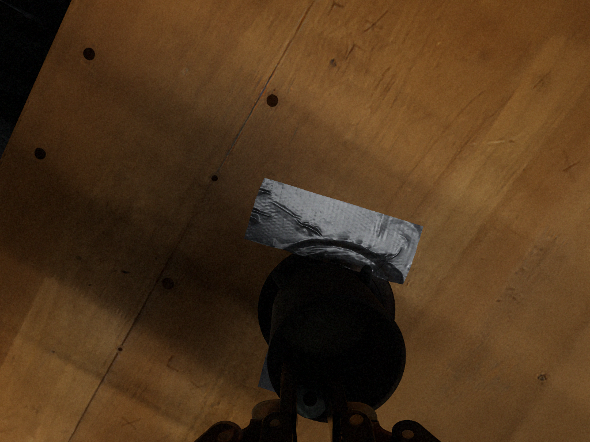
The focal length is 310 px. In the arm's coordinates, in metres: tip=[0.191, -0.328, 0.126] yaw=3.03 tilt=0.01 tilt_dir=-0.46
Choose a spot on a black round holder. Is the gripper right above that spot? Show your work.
Black round holder: at (327, 315)
Where the gripper would land: (306, 314)
Error right in the image ≈ 0.017 m
Error up in the image ≈ -0.001 m
Image right, in the arm's axes = (cos(yaw), sin(yaw)) = (cos(3.03), sin(3.03)) = (-0.994, 0.111)
Image up, in the arm's axes = (-sin(yaw), cos(yaw)) = (-0.111, -0.994)
Move = error right × image right + error up × image up = 0.017 × (-0.994, 0.111) + (-0.001) × (-0.111, -0.994) = (-0.017, 0.003) m
Target = tip + move = (0.191, -0.328) + (-0.017, 0.003) = (0.174, -0.325) m
Length of the move = √((-0.017)² + 0.003²) = 0.017 m
Lined up (within 0.02 m)? 0.017 < 0.02, so yes
